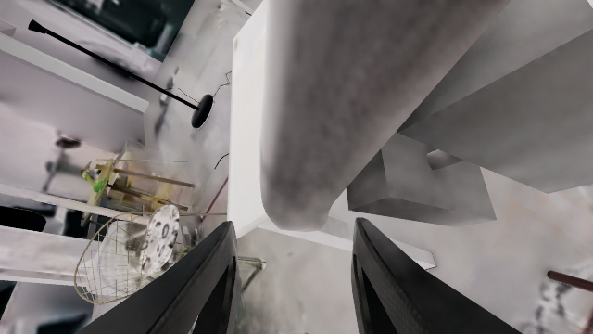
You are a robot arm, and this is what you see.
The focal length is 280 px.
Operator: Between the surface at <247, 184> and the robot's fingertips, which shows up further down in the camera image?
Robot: the robot's fingertips
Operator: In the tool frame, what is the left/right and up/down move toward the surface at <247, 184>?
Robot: left: 7.6 cm, down: 19.7 cm
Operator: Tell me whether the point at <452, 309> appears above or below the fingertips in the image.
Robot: below
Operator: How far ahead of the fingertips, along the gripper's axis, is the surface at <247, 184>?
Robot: 31.8 cm
